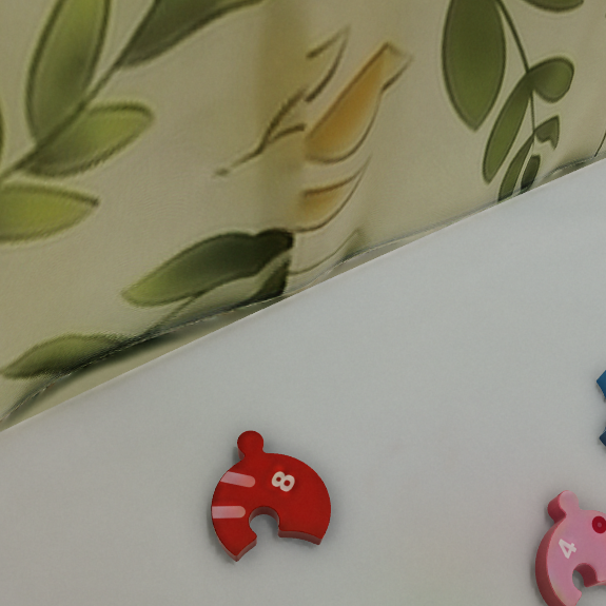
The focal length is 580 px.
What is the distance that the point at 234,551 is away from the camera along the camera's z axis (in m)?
0.22

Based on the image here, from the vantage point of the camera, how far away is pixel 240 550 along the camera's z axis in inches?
8.60

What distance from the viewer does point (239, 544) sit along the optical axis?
22.0 centimetres

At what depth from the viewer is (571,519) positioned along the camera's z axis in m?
0.23

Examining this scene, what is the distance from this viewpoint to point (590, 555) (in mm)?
223

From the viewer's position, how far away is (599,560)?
0.22 m

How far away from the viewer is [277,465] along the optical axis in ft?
0.80

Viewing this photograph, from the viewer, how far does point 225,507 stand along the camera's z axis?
0.23 meters
